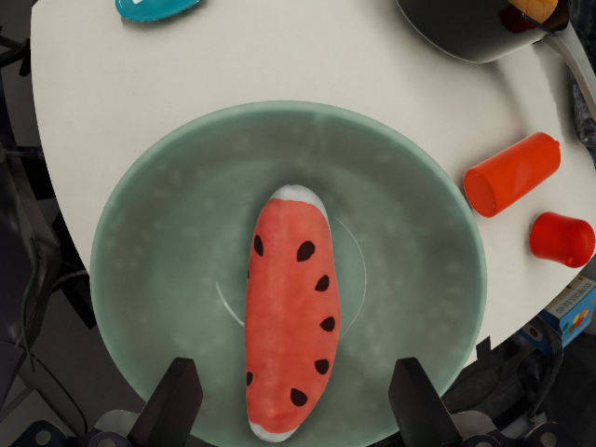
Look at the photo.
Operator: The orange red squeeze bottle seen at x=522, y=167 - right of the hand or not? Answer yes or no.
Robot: Yes
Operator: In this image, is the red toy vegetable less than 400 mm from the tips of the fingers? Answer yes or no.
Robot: Yes
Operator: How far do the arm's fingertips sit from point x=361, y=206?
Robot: 85 mm
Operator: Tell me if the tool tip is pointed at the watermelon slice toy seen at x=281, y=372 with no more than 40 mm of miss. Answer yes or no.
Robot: Yes
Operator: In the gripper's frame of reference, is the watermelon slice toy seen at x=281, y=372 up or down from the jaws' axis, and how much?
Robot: Down by 21 mm
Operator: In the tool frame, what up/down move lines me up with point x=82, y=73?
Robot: Up by 170 mm
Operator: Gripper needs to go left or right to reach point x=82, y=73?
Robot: Left
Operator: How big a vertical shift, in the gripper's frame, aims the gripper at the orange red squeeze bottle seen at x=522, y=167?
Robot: Up by 82 mm
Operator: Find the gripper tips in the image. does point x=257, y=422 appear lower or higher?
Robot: Lower
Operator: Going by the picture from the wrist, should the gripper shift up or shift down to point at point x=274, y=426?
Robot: Down
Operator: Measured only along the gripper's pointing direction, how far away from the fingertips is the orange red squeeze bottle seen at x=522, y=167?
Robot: 59 mm
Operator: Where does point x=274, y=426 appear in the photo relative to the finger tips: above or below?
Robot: Below
